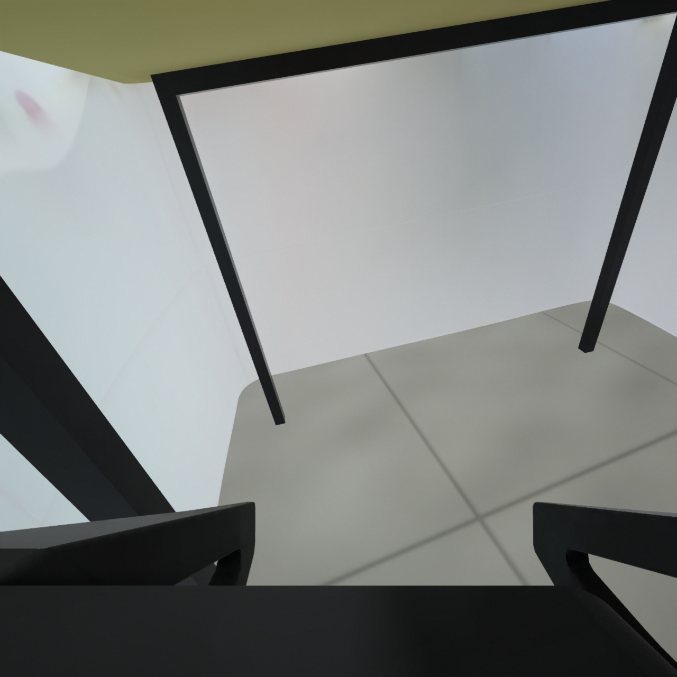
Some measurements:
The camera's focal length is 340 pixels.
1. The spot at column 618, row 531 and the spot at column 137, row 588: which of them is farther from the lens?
the spot at column 618, row 531
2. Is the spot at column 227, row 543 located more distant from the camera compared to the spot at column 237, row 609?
yes
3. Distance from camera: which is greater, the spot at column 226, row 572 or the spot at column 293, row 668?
the spot at column 226, row 572
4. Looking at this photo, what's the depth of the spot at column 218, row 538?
7.2 centimeters
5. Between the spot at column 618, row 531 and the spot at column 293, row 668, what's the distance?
8.1 centimeters
